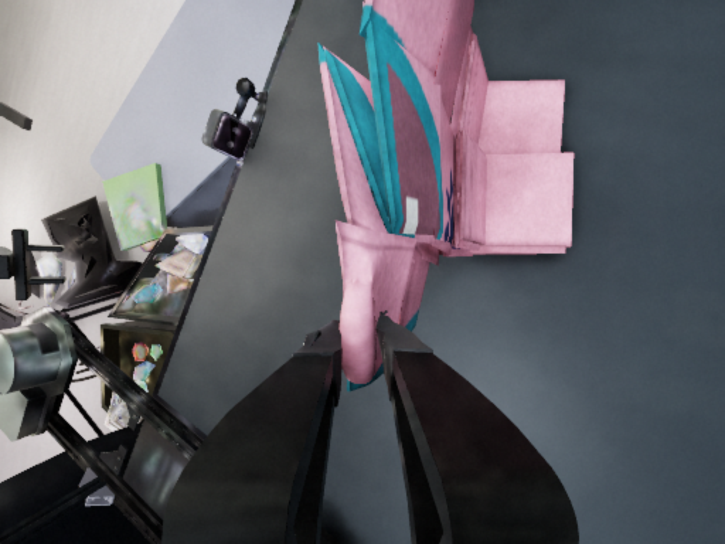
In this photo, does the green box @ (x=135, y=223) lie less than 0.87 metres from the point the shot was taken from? No.
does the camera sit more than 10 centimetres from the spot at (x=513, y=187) Yes.
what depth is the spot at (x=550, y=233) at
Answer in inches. 10.9 inches.
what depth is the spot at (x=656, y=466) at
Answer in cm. 27.6 centimetres.
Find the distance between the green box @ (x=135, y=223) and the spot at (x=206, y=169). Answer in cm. 34.8 centimetres.
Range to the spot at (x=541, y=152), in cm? 28.7 centimetres.
